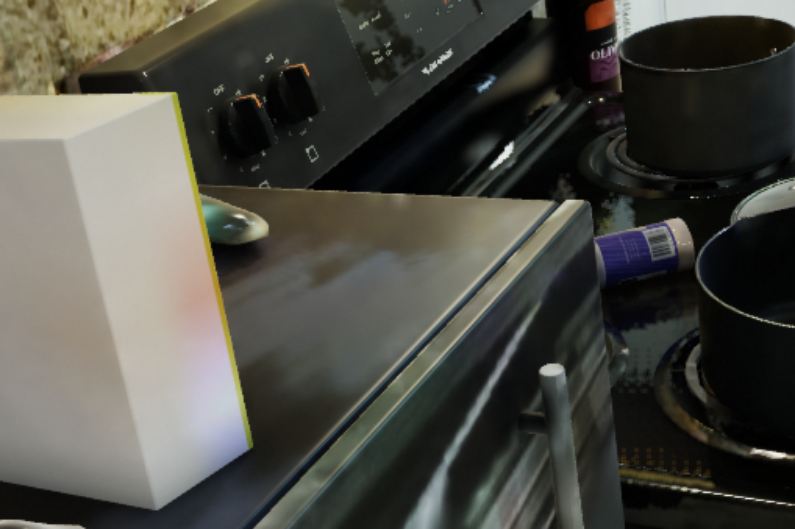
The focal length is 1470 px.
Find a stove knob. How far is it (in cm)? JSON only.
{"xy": [289, 91], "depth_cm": 114.1}
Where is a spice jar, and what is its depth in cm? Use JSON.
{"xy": [648, 252], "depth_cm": 123.8}
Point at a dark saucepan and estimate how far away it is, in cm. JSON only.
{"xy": [736, 108], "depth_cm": 137.8}
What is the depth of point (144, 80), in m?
1.03
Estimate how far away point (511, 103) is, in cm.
157.8
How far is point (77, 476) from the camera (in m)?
0.63
